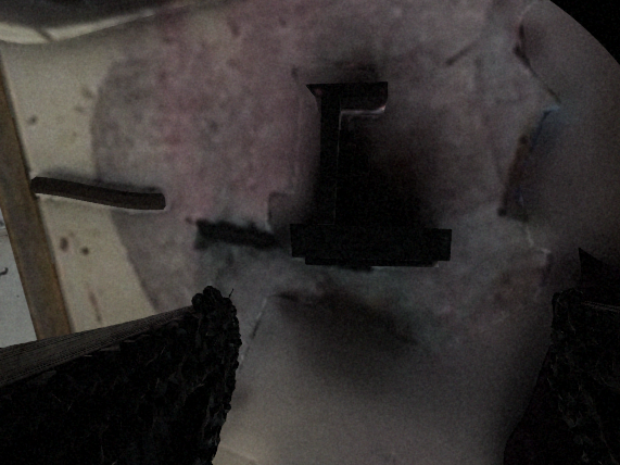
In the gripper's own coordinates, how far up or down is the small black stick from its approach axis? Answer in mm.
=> 13 mm up
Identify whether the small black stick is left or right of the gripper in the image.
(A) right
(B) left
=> B
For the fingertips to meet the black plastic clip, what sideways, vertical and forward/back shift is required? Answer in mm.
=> 8 mm left; 4 mm up; 37 mm forward
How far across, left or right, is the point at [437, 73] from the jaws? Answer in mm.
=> 19 mm right
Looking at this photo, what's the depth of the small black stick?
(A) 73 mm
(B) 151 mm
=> B
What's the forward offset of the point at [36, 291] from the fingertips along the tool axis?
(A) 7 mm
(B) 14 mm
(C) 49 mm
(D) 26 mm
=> C
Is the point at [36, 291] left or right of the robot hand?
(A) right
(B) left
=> B
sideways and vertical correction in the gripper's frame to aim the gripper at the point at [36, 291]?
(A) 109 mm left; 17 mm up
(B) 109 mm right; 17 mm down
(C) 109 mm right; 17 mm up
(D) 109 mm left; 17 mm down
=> D
